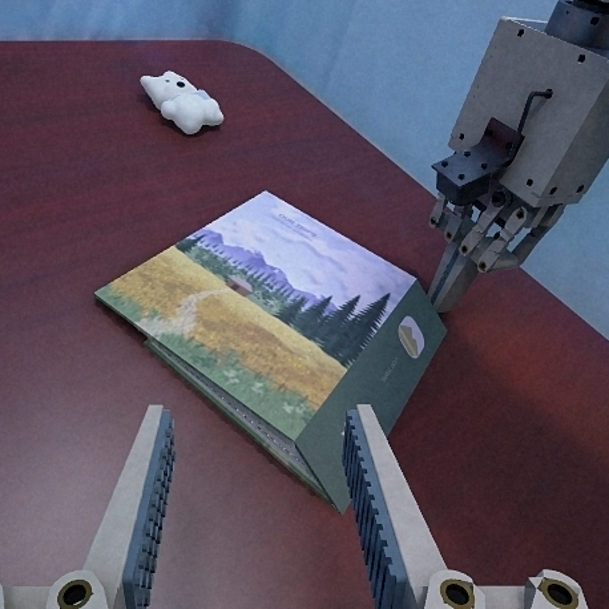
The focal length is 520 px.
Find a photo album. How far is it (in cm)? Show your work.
Location: (253, 313)
Opposite edges: (191, 235), (400, 415)
Size in pixels = √((400 - 191)² + (415 - 235)²) = 276 px
True size ≈ 18.1 cm
Distance from the camera = focal length · true size / size in pixels = 520 · 18.1 / 276 = 34.1 cm
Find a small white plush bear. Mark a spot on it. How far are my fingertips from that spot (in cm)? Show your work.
Where the fingertips would meet: pixel (259, 428), depth ≈ 15.9 cm
Small white plush bear: pixel (182, 95), depth ≈ 46.0 cm
Ahead = object depth - fingertip depth = 46.0 - 15.9 = 30.1 cm
Right of the fingertips ≈ -6.2 cm
Down from the fingertips ≈ -21.3 cm
Total distance = √(ahead² + right² + down²) = √(30.1² + (-6.2)² + (-21.3)²) = 37.4 cm
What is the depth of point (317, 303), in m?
0.345
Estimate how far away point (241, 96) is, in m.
0.555
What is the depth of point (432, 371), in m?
0.365
